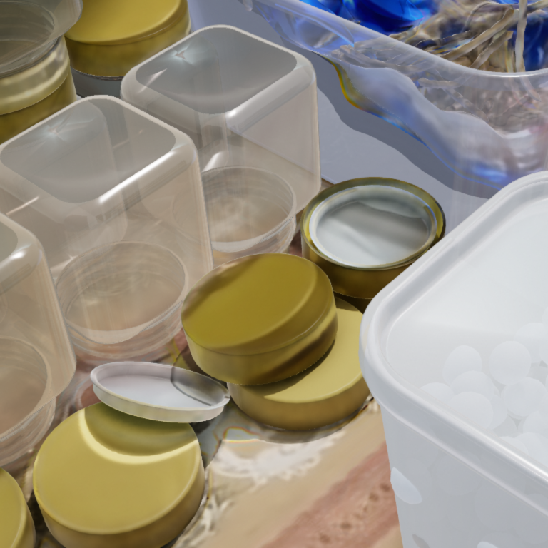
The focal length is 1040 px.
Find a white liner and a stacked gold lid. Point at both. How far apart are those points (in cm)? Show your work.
White liner: pixel (208, 397), depth ≈ 38.3 cm
Stacked gold lid: pixel (287, 330), depth ≈ 36.7 cm
Difference in the image plane ≈ 3.8 cm
Depth difference = 38.3 - 36.7 = 1.6 cm
Straight-line distance = √(difference in the image plane² + depth difference²) = √(3.8² + 1.6²) = 4.1 cm
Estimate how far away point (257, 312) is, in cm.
37.8
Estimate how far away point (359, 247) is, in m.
0.408
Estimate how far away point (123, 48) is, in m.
0.418
